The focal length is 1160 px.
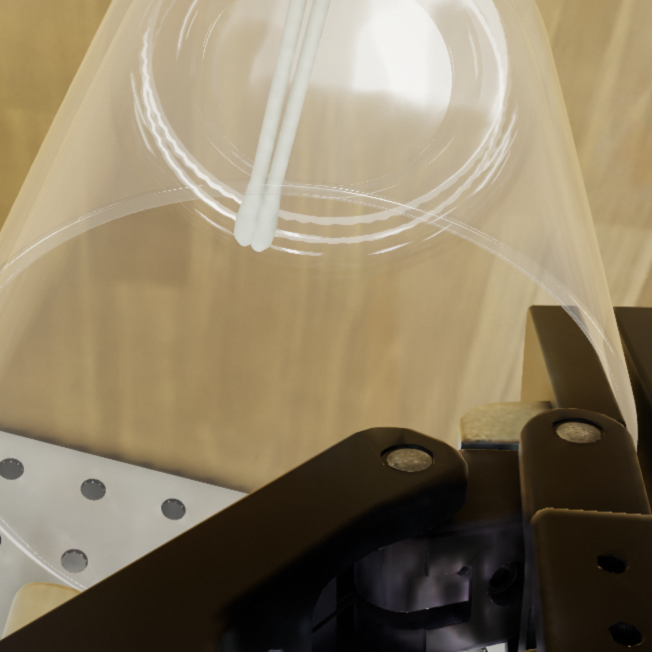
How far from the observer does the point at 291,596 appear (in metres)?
0.101

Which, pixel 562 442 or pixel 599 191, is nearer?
pixel 562 442

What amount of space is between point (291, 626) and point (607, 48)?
7.56 inches

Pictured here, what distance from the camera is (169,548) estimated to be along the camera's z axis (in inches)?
4.02

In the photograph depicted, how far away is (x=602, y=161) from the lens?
0.919 feet

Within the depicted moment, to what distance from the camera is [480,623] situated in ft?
0.403

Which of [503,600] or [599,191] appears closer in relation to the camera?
[503,600]

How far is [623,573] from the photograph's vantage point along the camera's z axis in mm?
91

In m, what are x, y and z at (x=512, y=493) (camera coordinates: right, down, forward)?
(0.020, 0.018, 0.124)

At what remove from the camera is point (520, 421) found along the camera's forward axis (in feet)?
0.452

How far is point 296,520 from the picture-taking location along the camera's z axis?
10.6cm

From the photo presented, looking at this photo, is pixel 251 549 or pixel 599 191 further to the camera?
pixel 599 191

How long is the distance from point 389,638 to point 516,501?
0.77 inches

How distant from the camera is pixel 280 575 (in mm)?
99

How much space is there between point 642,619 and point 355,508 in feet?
0.101

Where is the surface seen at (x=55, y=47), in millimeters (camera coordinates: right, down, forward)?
(-62, -64, 267)

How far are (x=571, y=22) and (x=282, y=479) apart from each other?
0.174 m

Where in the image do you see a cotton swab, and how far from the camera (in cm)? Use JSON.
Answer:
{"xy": [261, 232], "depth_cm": 23.1}
